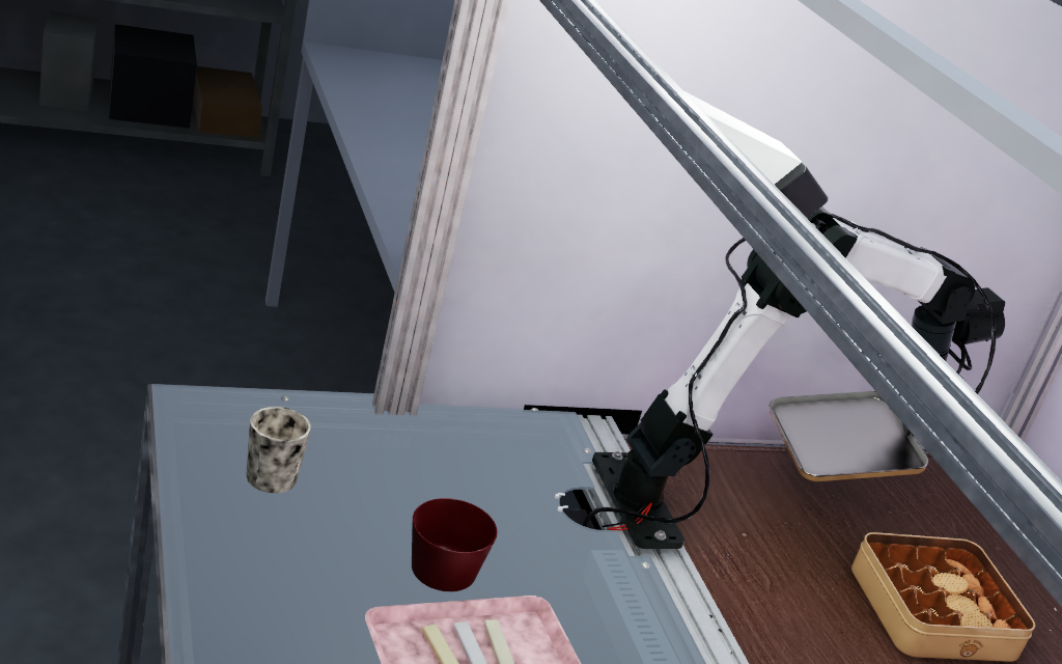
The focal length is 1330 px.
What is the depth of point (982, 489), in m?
0.679
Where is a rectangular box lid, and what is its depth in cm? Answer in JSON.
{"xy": [860, 436], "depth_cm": 193.7}
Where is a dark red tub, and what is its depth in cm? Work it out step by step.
Position in the image: (466, 527)
Edge pixels: (454, 499), (454, 591)
Size in the image = 591 − 499 = 92 px
Physical size ≈ 11.4 cm
Distance from the camera = focal length × physical size ÷ size in the image = 1330 × 11.4 ÷ 92 = 164.8 cm
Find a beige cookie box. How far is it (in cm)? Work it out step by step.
Position in the image: (894, 612)
Edge pixels: (864, 592), (1022, 604)
Size in the image = √((1022 − 864)² + (604 − 592)²) = 158 px
Physical size ≈ 20.6 cm
Distance from the camera = focal length × physical size ÷ size in the image = 1330 × 20.6 ÷ 158 = 173.4 cm
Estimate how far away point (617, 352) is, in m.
1.984
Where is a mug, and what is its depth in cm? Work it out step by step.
Position in the image: (276, 451)
Edge pixels: (275, 492), (281, 406)
Size in the image = √((281 − 275)² + (492 − 406)²) = 86 px
Physical size ≈ 10.9 cm
Distance from the camera = focal length × physical size ÷ size in the image = 1330 × 10.9 ÷ 86 = 168.6 cm
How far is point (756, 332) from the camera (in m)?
1.713
